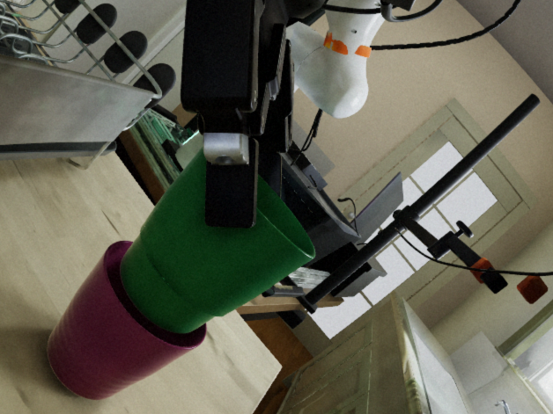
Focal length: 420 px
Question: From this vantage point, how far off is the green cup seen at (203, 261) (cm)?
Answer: around 19 cm

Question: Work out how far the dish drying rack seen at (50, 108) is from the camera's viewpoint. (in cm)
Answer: around 26 cm

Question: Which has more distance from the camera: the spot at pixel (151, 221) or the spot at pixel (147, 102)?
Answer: the spot at pixel (147, 102)

